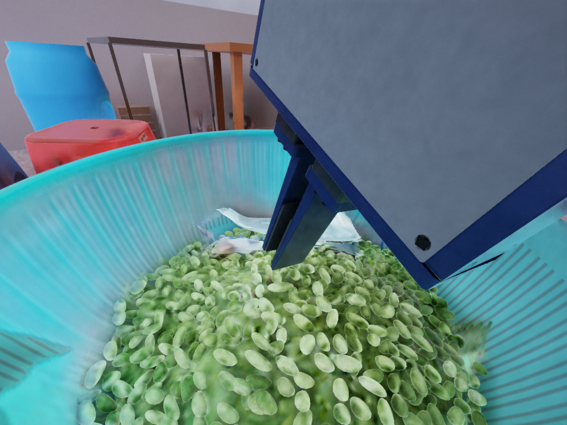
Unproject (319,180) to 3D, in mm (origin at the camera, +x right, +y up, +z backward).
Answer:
(16, 14, -107)

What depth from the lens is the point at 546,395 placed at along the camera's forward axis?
14.0 centimetres

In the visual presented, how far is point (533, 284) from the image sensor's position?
17.7 centimetres

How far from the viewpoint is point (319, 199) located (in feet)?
0.413

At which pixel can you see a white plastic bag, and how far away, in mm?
(339,229), 330 mm

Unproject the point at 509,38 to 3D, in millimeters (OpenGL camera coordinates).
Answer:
(44, 34, -46)

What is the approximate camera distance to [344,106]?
0.085 meters

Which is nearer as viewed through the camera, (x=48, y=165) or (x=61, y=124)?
(x=48, y=165)

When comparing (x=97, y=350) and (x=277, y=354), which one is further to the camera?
(x=97, y=350)

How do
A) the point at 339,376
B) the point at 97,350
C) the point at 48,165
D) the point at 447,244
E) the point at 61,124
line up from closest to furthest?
the point at 447,244
the point at 339,376
the point at 97,350
the point at 48,165
the point at 61,124

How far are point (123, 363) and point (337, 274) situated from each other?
0.188 meters

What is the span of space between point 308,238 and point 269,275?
0.240 feet

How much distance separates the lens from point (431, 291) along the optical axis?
234 millimetres

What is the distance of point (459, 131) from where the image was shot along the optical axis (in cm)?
5.5

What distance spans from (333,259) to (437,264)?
19.2 cm

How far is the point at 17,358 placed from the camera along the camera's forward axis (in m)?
0.145

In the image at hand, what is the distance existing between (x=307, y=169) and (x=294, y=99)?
39mm

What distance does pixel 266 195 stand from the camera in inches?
14.70
